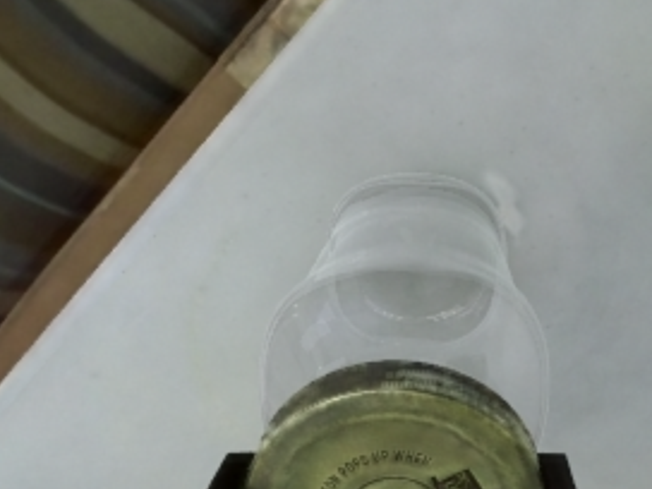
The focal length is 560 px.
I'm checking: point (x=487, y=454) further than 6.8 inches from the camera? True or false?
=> false
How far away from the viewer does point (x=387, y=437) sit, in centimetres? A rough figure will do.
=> Looks like 11 centimetres.
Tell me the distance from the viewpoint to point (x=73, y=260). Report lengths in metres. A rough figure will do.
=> Close to 0.36 metres.
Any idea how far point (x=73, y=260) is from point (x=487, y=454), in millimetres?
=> Best guess: 308 millimetres.
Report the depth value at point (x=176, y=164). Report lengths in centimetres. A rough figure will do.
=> The depth is 33 centimetres.
